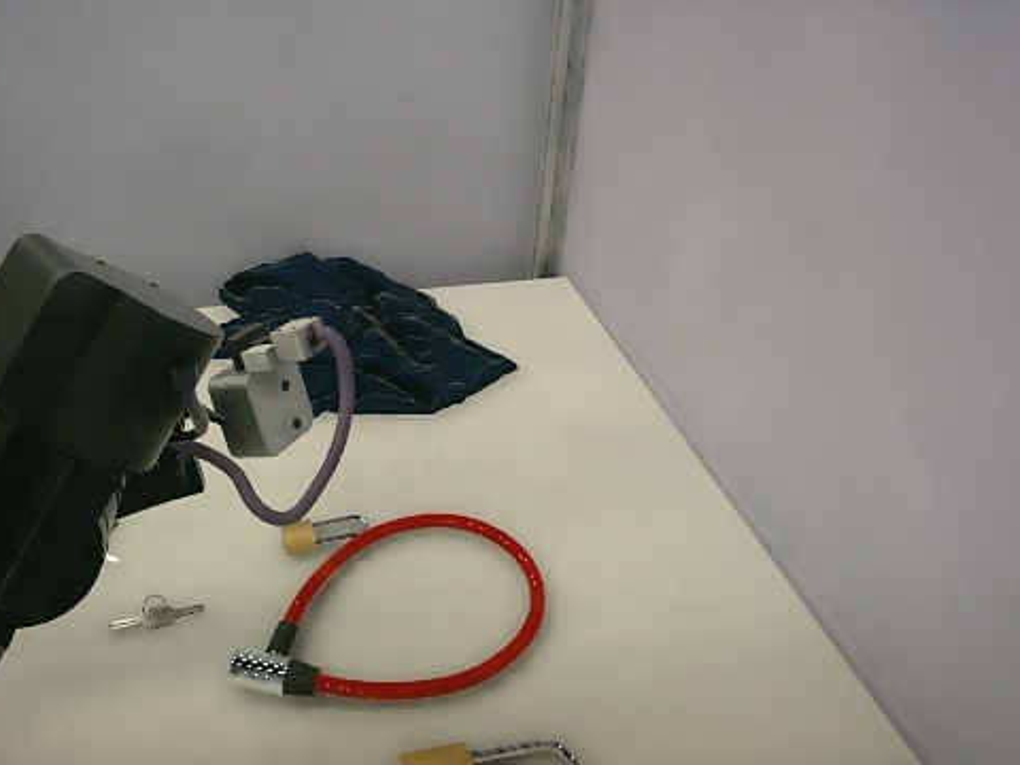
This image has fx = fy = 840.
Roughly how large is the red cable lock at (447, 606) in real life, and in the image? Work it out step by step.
True size ≈ 19.5 cm
Opposite edges: (289, 606), (545, 606)
Apparent size = 545 - 289 = 256 px
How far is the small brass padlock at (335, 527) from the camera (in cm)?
71.6
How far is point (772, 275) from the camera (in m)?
0.66
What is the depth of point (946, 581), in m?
0.52
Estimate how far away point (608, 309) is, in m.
0.99
